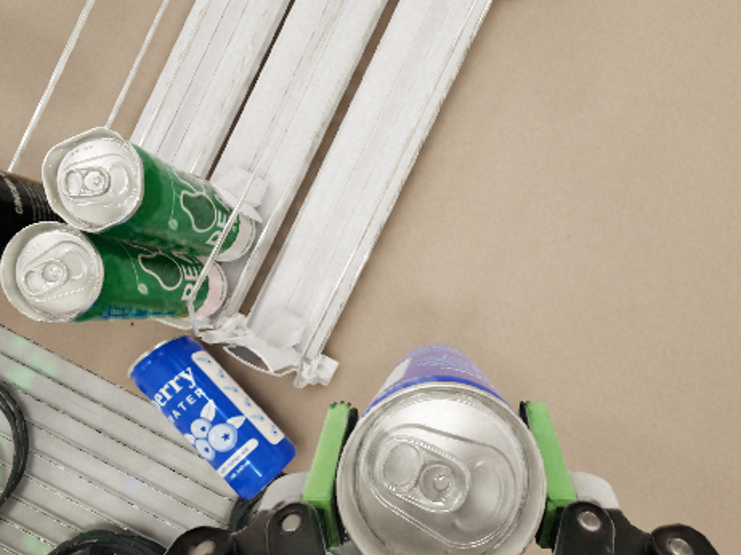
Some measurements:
alignment offset from the tool axis to the white can rack seen at 202,103: 18.8 centimetres to the left / 8.3 centimetres up
forward reach from the gripper tips to the green can seen at 95,196: 10.0 centimetres
L/R of the green can seen at 95,196 w.r.t. gripper: Left
